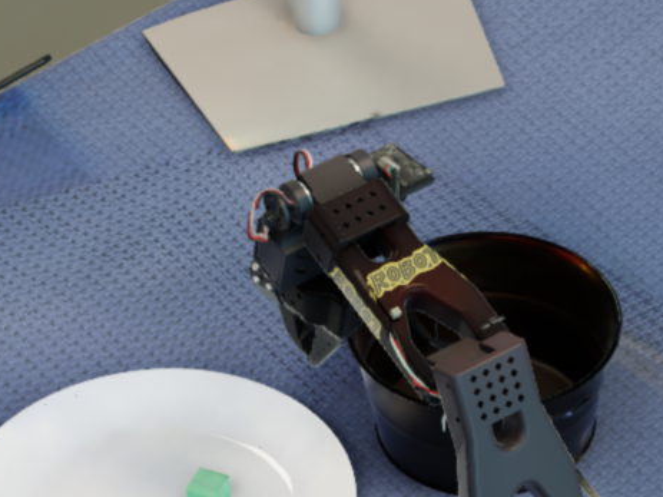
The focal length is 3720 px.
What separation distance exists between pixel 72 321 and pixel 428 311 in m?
0.432

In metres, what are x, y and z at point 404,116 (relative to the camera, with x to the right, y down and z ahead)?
(0.051, -0.092, 2.589)

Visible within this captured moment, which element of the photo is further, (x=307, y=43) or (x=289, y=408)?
(x=307, y=43)

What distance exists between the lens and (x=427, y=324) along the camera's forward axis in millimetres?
2373

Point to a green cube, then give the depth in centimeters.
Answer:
[214,493], 226.8 centimeters

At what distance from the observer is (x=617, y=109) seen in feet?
8.482

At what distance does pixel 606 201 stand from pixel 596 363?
206mm

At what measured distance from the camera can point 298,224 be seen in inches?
82.02

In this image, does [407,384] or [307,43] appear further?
[307,43]

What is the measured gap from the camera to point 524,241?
2.347 metres

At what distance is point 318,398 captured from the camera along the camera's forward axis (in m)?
2.366

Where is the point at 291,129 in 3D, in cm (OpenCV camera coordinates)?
(-2.8, -8.2, 257.5)

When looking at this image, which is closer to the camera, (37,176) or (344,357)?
(344,357)

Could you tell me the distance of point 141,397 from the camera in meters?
2.358

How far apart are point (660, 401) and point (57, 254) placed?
16.72 inches

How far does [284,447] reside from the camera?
7.619 ft

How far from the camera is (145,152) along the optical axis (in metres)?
2.569

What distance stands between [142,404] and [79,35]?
1.603m
